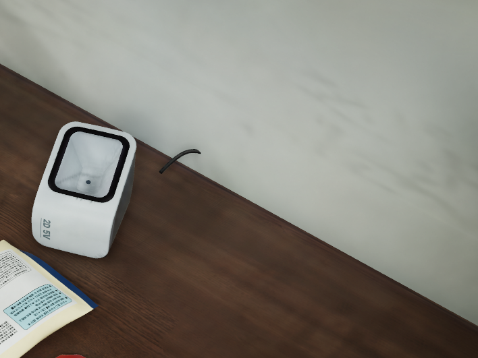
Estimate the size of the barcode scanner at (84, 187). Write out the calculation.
True size ≈ 13.9 cm
Edge pixels: (69, 252), (100, 126)
Apparent size = sqrt((100 - 69)^2 + (252 - 126)^2) = 130 px
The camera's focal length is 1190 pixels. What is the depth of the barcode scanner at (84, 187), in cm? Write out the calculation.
Distance = focal length * true size / apparent size = 1190 * 13.9 / 130 = 127.2 cm
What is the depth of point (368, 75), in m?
1.139
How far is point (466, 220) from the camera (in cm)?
115.4
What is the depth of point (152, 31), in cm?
129.6
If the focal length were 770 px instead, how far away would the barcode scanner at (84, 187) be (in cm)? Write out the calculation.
Distance = focal length * true size / apparent size = 770 * 13.9 / 130 = 82.3 cm
